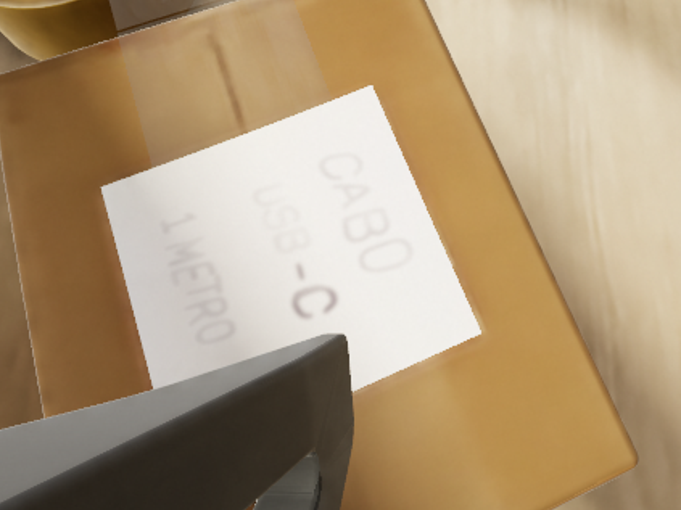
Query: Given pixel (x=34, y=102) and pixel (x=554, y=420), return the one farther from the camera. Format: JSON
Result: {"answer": "pixel (x=34, y=102)"}
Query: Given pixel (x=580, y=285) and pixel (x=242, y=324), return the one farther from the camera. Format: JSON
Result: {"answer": "pixel (x=580, y=285)"}
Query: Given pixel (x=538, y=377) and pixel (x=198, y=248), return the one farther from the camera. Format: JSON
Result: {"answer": "pixel (x=198, y=248)"}
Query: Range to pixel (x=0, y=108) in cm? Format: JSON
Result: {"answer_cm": 20.1}
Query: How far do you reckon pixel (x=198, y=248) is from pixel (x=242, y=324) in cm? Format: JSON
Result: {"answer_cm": 2.1}
